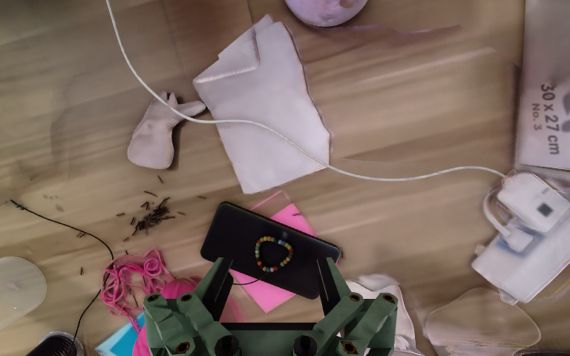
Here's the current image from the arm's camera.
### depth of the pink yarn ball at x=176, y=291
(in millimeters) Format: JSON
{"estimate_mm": 261}

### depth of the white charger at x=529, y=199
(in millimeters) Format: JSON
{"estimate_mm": 245}

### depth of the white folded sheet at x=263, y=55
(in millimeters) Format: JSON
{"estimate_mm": 251}

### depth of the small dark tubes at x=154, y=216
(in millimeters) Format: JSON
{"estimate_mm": 279}

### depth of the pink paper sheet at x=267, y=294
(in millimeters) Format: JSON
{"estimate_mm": 298}

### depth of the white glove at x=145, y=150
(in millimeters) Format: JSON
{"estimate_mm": 249}

